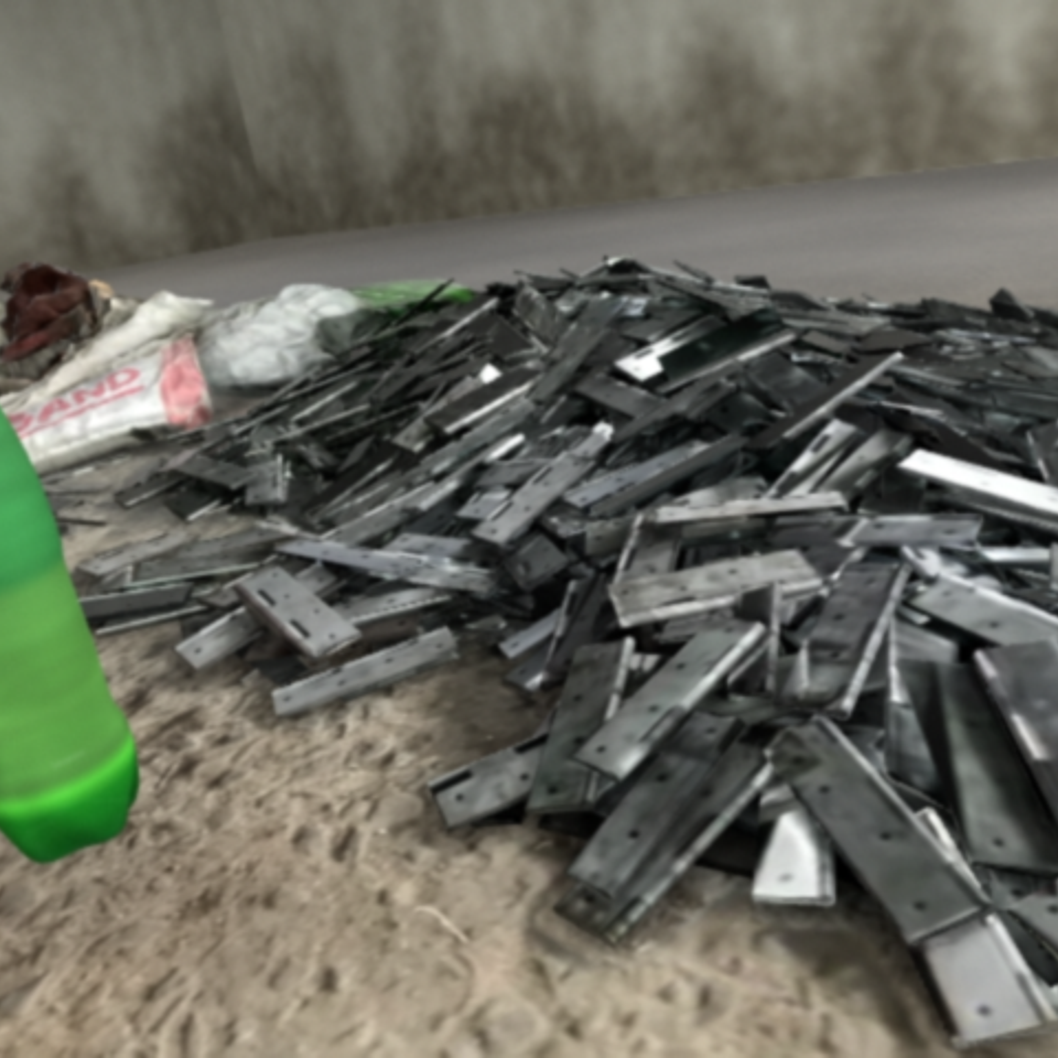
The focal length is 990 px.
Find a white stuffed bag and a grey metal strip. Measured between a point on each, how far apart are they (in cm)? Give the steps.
White stuffed bag: pixel (243, 360), depth ≈ 137.0 cm
Grey metal strip: pixel (816, 671), depth ≈ 50.5 cm
Difference across the image ≈ 66.8 cm
Depth difference = 137.0 − 50.5 = 86.5 cm
Total distance = √(difference across the image² + depth difference²) = √(66.8² + 86.5²) = 109.3 cm
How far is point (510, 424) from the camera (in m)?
0.925
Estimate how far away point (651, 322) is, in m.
1.020
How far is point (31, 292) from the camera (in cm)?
137.1
